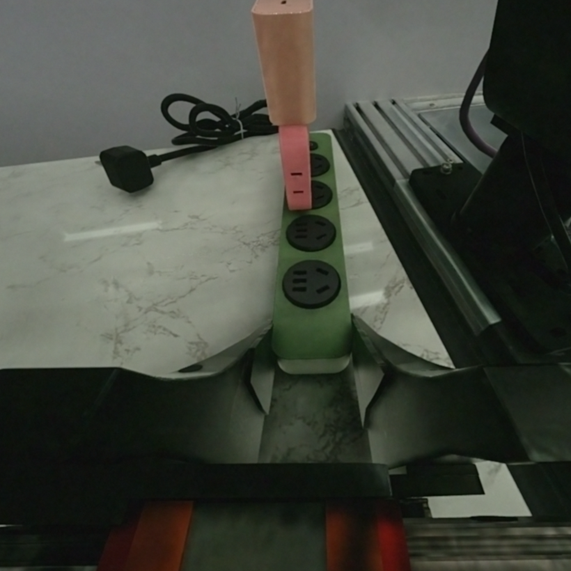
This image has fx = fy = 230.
- Order the pink block seen at (292, 149) and the black coiled cord seen at (135, 174) by distance to the camera: which is closest?
- the pink block
- Can I get the width of the pink block seen at (292, 149)? In millimeters, please.
- Probably around 17 mm.
- Depth reading at the green block seen at (317, 340)? In millimeters, please.
- That's 127 mm.
